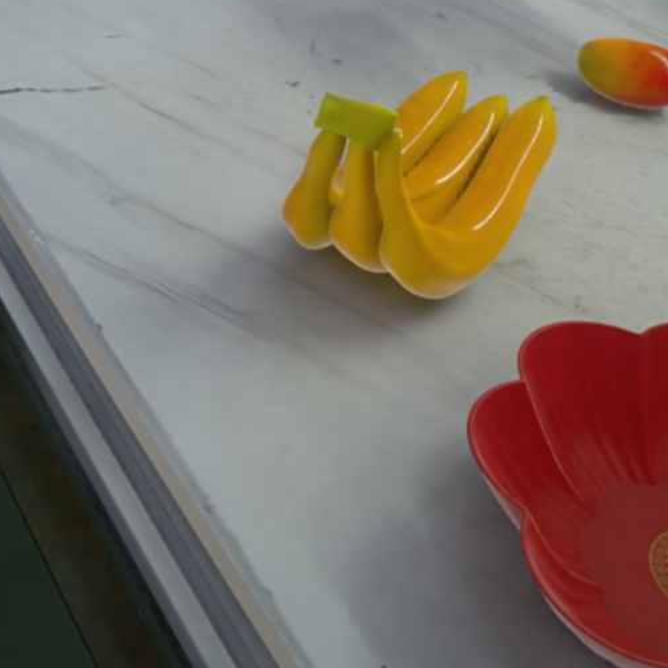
**Depth of the red orange fake fruit near (667, 76) from the viewer?**
Maybe 97.2 cm.

**Depth to the point at (248, 287), please.**
The point at (248, 287) sits about 71.1 cm away.

**Compare the depth of the point at (51, 494) and the point at (432, 36). Which is farther?**
That would be the point at (432, 36).

**Pick the nearer of the point at (67, 14) and the point at (222, 236).**
It's the point at (222, 236).

**How far are the point at (222, 236) and the red orange fake fruit near (667, 76) from each other?**
~39.7 cm

**distance the point at (51, 494) and the point at (342, 4)**
49.0 cm

**How far is the point at (248, 287) from the point at (270, 23)?**
Around 32.1 cm, point to point.

